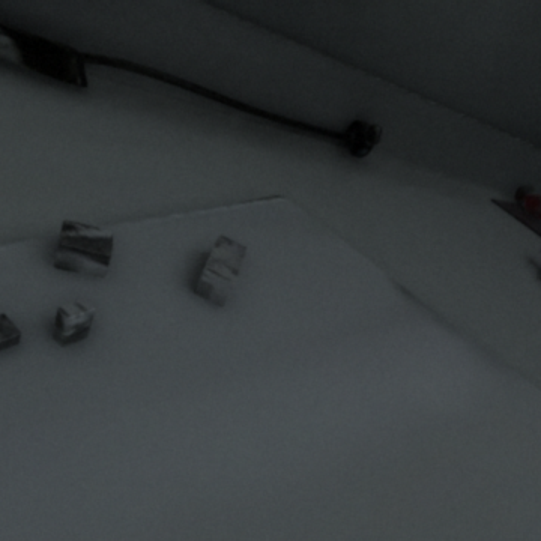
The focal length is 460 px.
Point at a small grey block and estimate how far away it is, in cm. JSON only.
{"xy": [72, 317], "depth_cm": 19.6}
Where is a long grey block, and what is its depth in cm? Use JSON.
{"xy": [217, 286], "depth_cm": 26.4}
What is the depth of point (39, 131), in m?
0.346
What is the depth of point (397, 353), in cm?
31.6
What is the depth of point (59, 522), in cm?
15.5
